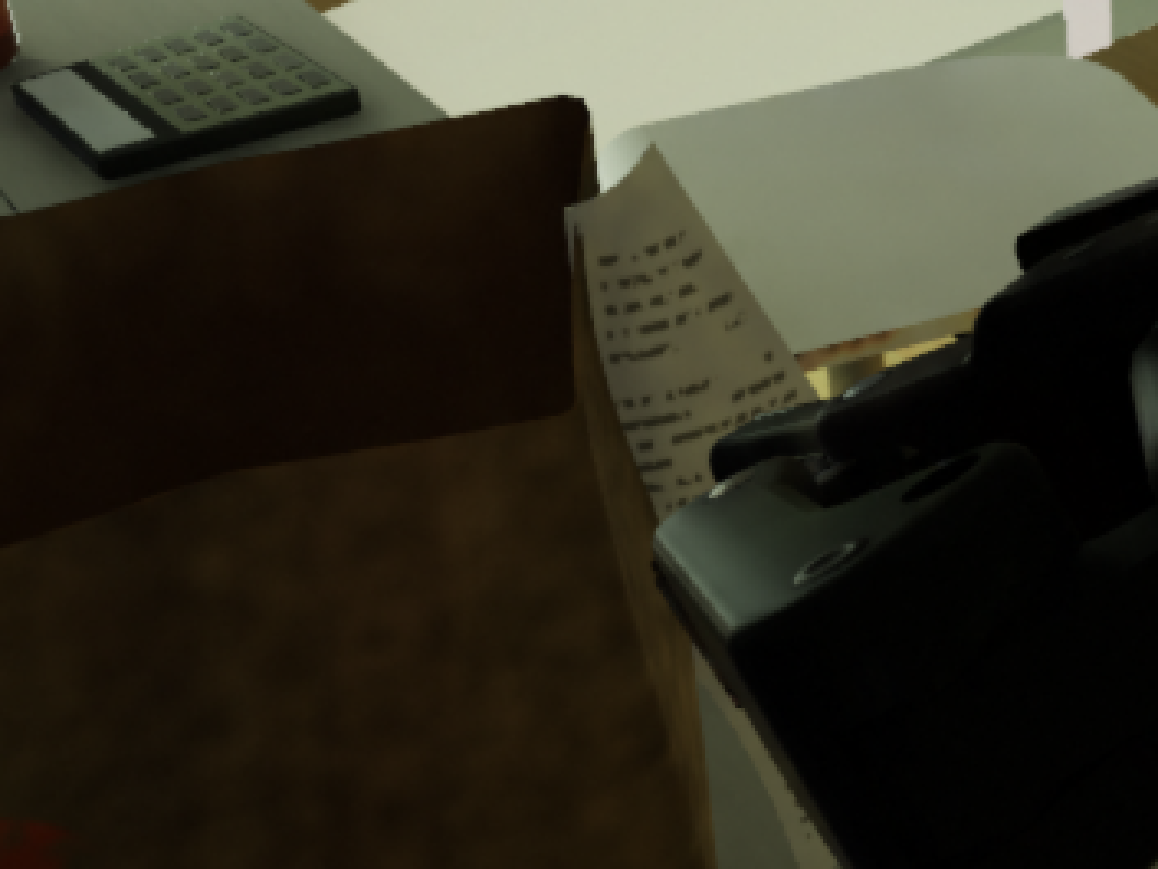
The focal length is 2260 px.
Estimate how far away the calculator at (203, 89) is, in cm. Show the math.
Physical span ≈ 14.8 cm
Endpoints: (49, 131), (311, 60)
Span in the image = √((311 − 49)² + (131 − 60)²) = 271 px
Depth = focal length × physical span ÷ span in the image = 2260 × 14.8 ÷ 271 = 123.4 cm
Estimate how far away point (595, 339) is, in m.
0.395
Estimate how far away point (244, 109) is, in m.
1.250
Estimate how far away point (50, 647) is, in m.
0.342
